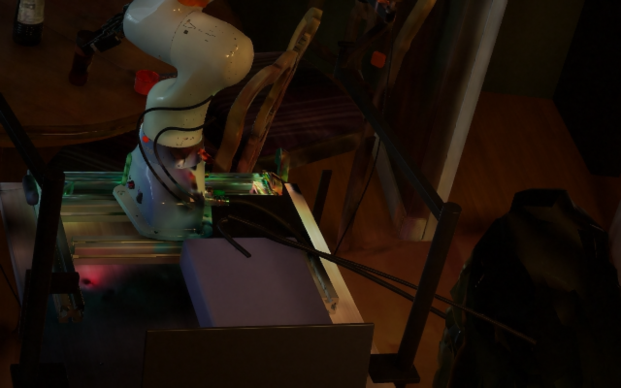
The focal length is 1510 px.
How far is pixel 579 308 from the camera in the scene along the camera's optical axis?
2985 millimetres

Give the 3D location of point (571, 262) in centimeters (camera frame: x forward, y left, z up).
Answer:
(299.2, -51.5, -13.5)

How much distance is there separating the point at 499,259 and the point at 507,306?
9.5cm

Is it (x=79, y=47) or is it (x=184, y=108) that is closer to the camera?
(x=184, y=108)

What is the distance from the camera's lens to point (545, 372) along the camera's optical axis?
3.030 m

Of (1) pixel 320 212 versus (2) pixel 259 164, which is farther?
(2) pixel 259 164

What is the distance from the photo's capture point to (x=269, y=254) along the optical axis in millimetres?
2772

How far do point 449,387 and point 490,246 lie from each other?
1.217ft

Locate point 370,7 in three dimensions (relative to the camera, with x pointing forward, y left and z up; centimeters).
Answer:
(408.6, -16.1, 50.4)

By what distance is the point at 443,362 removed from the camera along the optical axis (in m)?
3.474

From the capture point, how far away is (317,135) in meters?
3.965

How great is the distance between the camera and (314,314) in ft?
8.695

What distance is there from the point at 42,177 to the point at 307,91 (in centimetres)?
190.6

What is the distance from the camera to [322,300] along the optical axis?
2.695m

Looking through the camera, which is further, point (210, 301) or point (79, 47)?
point (79, 47)

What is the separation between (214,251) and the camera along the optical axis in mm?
2746

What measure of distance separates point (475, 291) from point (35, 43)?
3.726ft
